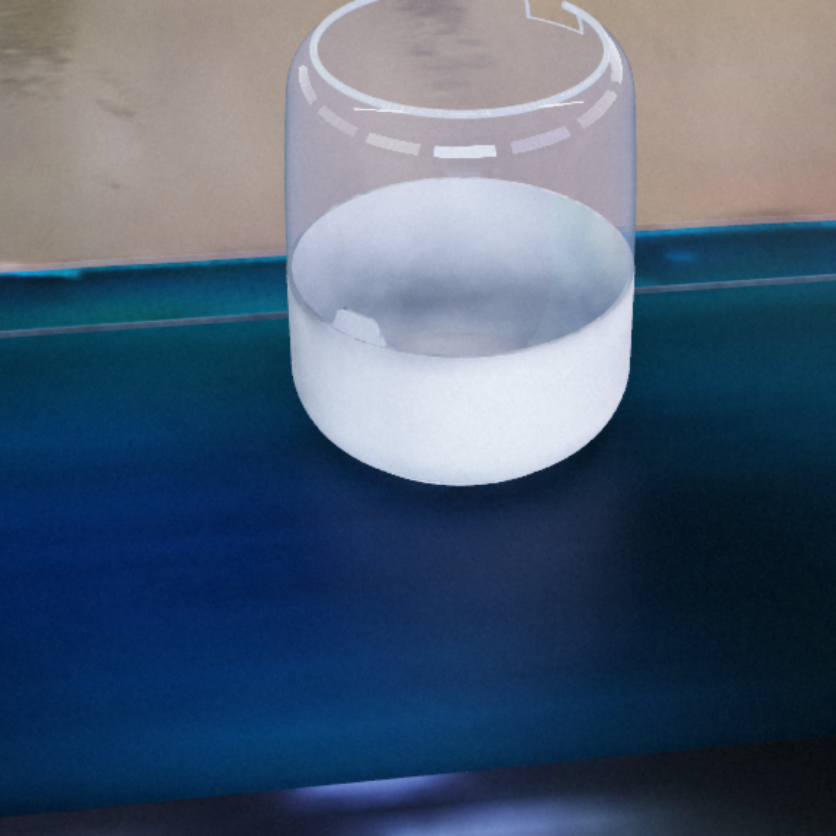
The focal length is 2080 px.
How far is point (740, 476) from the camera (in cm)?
99.5
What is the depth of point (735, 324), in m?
1.104
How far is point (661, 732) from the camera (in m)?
0.853
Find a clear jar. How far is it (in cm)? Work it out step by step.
Pixel: (412, 360)
Opposite edges: (285, 242), (633, 242)
Apparent size = 633 - 285 = 348 px
Actual size ~ 15.8 cm
Depth = focal length * actual size / apparent size = 2080 * 15.8 / 348 = 94.4 cm
